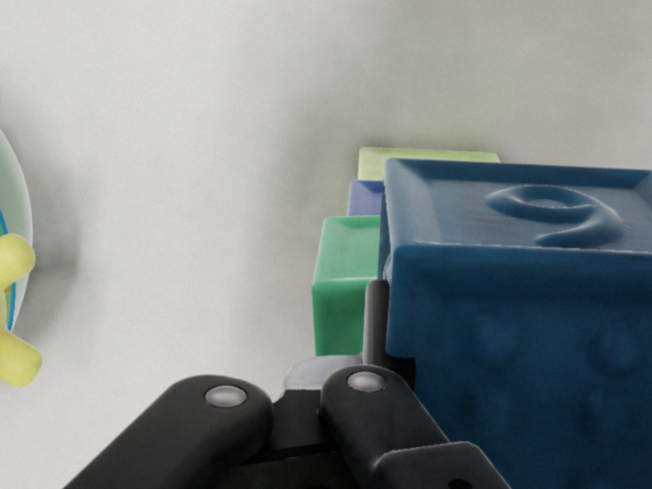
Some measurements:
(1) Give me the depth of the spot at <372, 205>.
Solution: Roughly 29.2 centimeters.
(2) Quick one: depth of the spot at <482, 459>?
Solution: Roughly 9.9 centimeters.
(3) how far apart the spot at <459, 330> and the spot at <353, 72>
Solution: Roughly 23.2 centimeters.
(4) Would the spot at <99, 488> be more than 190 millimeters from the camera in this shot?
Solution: No.
